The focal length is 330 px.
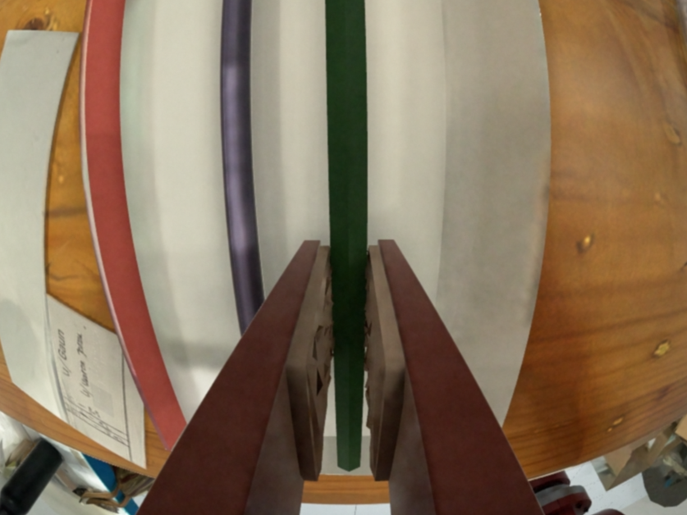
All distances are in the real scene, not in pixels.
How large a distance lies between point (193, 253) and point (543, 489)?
1.476ft

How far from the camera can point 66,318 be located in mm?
92

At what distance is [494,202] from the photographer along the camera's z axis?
2.73 inches

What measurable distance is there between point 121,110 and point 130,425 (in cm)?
12.5

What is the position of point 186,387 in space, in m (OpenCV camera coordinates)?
(-0.054, 0.045, 0.099)

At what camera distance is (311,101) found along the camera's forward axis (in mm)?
69

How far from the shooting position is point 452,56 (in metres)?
0.06

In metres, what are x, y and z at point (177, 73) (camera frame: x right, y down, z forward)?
(-0.042, -0.046, 0.066)

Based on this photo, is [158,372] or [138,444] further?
[138,444]

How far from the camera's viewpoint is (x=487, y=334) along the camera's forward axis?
0.08m

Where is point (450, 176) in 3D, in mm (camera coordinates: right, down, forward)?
(26, -19, 74)

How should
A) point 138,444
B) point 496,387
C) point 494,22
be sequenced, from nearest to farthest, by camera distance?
1. point 494,22
2. point 496,387
3. point 138,444

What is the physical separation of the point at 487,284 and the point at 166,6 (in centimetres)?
11.1

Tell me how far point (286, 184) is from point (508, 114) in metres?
0.05

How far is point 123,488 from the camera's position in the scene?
0.47 m

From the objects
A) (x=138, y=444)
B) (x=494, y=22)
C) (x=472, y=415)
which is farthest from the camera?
(x=138, y=444)

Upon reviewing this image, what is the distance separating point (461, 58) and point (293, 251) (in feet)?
0.20

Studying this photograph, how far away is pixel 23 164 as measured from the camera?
2.86 inches

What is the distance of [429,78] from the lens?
6.7 cm

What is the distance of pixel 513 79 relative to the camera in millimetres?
58

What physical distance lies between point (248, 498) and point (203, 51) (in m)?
0.09

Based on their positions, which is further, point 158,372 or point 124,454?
point 124,454

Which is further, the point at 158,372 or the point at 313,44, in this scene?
the point at 158,372
